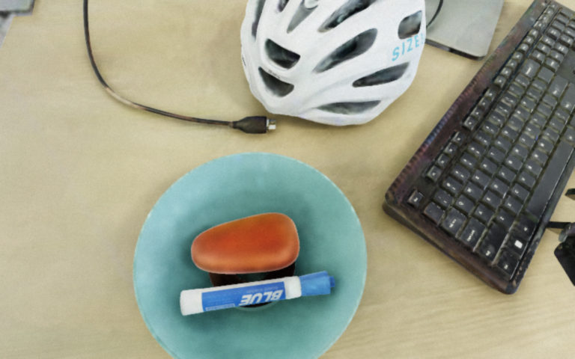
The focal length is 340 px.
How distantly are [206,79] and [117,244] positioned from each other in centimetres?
22.3

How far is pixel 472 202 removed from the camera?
0.327 meters

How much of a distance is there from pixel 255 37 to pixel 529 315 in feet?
1.195

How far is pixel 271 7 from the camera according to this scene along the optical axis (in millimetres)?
326

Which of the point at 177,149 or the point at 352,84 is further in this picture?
the point at 177,149

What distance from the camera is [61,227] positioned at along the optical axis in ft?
1.060

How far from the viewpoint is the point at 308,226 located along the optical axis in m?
0.321

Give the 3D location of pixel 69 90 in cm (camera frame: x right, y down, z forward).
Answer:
(-26.2, -10.8, 40.8)

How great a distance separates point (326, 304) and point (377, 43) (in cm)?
24.1

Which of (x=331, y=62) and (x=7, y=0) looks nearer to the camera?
(x=331, y=62)

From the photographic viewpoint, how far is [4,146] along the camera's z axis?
0.365 metres

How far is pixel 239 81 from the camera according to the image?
1.399 feet

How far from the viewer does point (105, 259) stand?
31.0cm

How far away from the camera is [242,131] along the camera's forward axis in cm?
38.3

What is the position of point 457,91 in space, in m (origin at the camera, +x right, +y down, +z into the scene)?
(0.217, -0.112, 0.434)

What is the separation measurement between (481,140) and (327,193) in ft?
0.636

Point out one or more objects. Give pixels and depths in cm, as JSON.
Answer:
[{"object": "black cable", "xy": [254, 126], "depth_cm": 37.6}, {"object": "blue marker", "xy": [260, 293], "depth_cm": 26.2}, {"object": "orange-red rounded block", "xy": [278, 238], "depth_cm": 27.7}, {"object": "black keyboard", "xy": [515, 109], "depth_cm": 38.7}]

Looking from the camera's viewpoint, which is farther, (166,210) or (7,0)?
(7,0)
